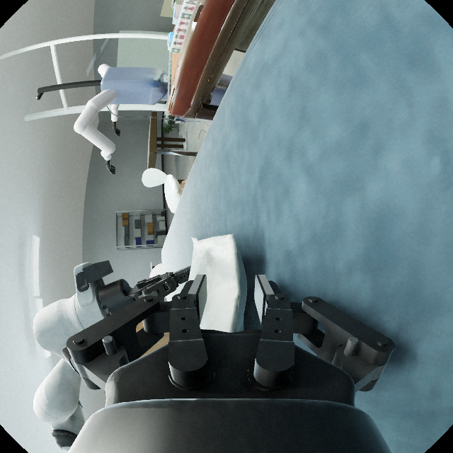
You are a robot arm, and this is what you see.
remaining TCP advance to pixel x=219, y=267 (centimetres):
5
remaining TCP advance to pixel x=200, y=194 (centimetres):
20
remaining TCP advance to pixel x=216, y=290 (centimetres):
4
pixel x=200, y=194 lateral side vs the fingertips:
left
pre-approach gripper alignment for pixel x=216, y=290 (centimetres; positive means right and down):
-1, 2
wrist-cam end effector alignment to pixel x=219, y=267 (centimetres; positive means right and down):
-1, 0
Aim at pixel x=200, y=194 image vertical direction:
up
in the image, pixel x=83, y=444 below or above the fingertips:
below
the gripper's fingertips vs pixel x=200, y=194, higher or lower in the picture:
lower
